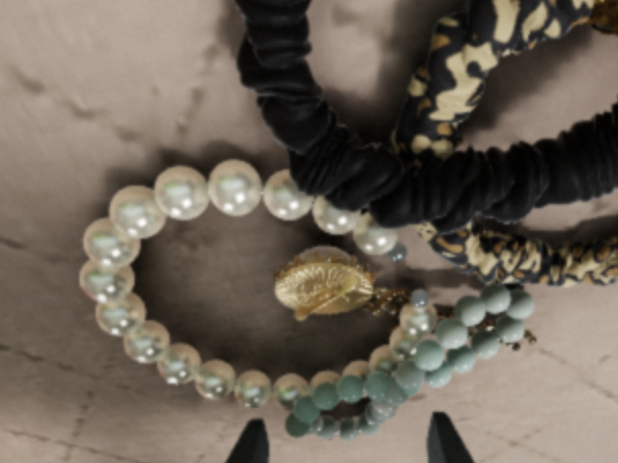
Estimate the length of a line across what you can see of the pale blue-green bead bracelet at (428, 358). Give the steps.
Actual size ≈ 6.1 cm
Edges: (298, 438), (531, 296)
Size in pixels = √((531 − 298)² + (438 − 296)²) = 273 px
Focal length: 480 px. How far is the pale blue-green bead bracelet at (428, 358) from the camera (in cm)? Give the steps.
Distance = focal length × actual size / size in pixels = 480 × 6.1 / 273 = 10.7 cm
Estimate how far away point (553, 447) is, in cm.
14.4
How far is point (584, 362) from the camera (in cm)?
11.8
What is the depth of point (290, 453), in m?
0.145
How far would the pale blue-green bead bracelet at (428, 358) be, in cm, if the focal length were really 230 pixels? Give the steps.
Distance = focal length × actual size / size in pixels = 230 × 6.1 / 273 = 5.1 cm
